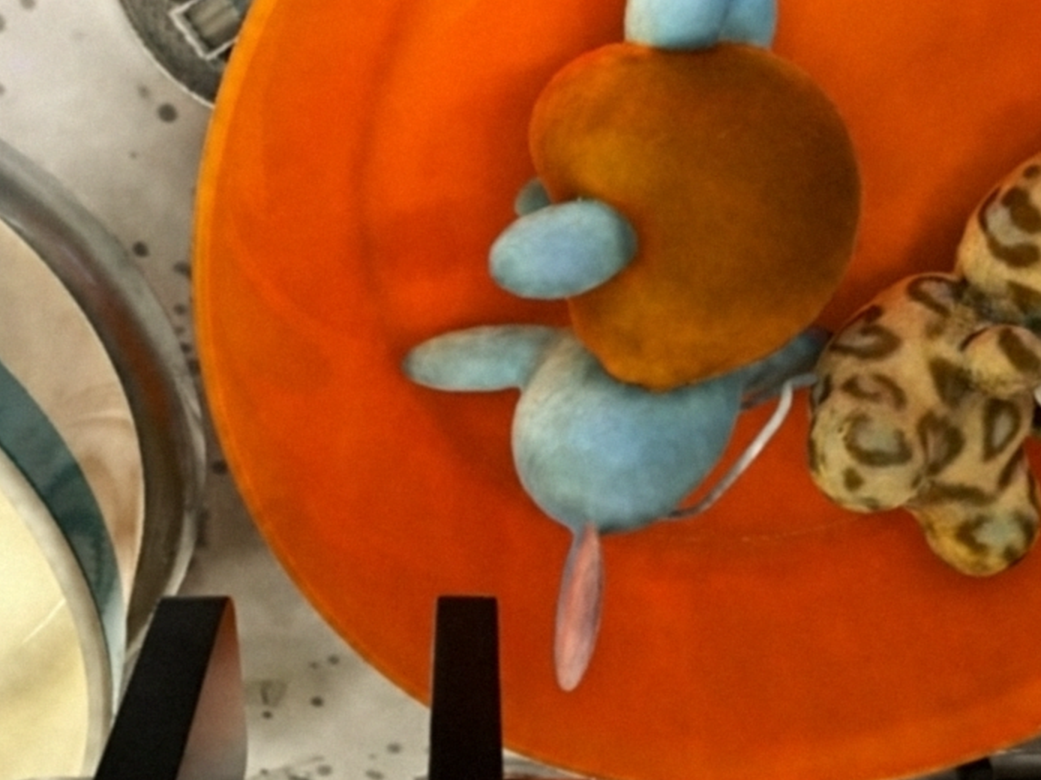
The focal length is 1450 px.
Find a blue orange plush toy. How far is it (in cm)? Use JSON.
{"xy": [714, 264], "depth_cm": 17.5}
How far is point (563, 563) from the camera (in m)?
0.24
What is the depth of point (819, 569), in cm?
24.7
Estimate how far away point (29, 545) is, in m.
0.24
